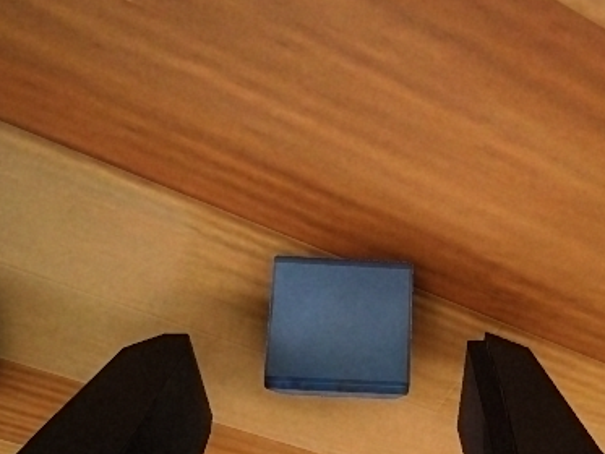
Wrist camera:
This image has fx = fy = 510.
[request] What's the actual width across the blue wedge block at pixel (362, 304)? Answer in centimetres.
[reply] 2.9
